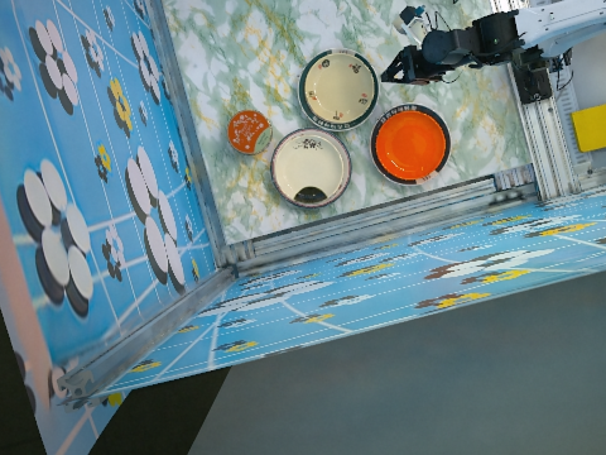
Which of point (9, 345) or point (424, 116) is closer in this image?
point (424, 116)

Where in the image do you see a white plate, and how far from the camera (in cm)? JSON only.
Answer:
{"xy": [285, 139], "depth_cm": 145.0}

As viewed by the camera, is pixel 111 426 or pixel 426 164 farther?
pixel 111 426

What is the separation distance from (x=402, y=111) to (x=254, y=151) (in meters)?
0.336

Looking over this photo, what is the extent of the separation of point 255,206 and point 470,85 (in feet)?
1.797

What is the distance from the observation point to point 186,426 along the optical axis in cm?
225.1

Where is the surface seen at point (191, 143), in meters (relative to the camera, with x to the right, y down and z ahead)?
(-0.253, -0.190, 1.497)

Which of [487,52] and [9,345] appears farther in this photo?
[9,345]

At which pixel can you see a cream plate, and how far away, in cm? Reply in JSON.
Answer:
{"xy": [299, 176], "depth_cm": 145.8}

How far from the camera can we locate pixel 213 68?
1.466 meters

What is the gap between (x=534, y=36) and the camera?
1119 mm

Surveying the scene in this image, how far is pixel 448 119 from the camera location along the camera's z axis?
4.803 feet

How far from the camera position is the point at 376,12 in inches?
57.48

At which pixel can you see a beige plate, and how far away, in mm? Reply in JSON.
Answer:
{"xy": [337, 95], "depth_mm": 1454}

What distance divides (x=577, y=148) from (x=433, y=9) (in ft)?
1.457

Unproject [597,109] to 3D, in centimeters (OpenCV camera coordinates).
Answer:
(64.8, -26.0, 144.3)

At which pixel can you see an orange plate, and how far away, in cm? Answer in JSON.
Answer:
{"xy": [399, 154], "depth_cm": 145.5}

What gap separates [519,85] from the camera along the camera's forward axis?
1.447m

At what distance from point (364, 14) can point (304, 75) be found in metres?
0.190

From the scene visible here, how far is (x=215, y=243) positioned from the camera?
149.9 centimetres

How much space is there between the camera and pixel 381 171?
57.03 inches
